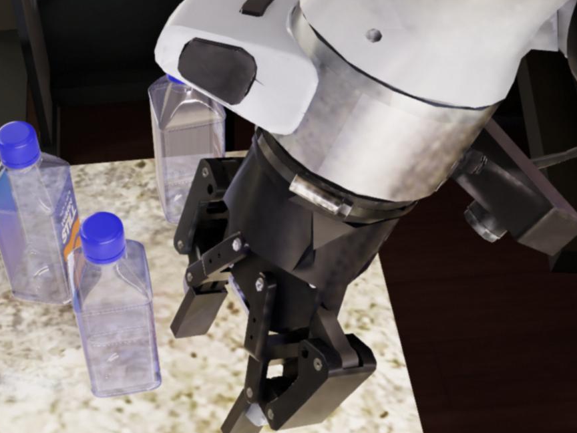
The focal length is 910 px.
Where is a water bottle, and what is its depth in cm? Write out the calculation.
Location: (109, 291)
Edges: (76, 324), (153, 312)
Size in pixels = sqrt((153 - 76)**2 + (324 - 312)**2) = 78 px
Real size ~ 5.7 cm
Depth = focal length * real size / size in pixels = 910 * 5.7 / 78 = 66.5 cm
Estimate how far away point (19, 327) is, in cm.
81.3
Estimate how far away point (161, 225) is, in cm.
87.8
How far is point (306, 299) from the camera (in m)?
0.407
